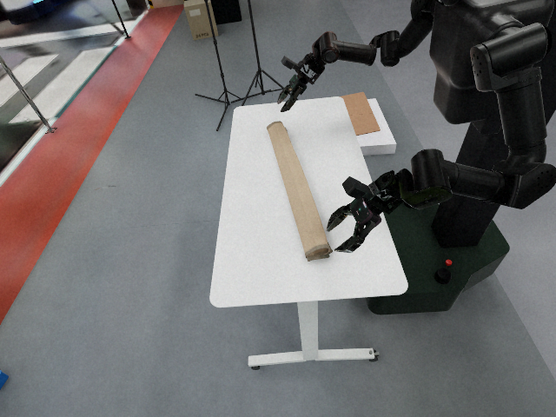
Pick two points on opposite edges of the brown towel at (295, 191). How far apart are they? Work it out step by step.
True size ≈ 8.8 cm
Opposite edges: (287, 194), (309, 187)
Size in pixels = √((309 − 287)² + (194 − 187)²) = 23 px
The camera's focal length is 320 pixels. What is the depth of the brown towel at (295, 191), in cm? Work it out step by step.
Depth = focal length × true size ÷ size in pixels = 320 × 8.8 ÷ 23 = 122.4 cm
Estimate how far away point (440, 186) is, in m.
0.725
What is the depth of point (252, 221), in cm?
118.7
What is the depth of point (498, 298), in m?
1.685
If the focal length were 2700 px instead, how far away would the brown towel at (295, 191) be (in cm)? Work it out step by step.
Depth = focal length × true size ÷ size in pixels = 2700 × 8.8 ÷ 23 = 1033.0 cm
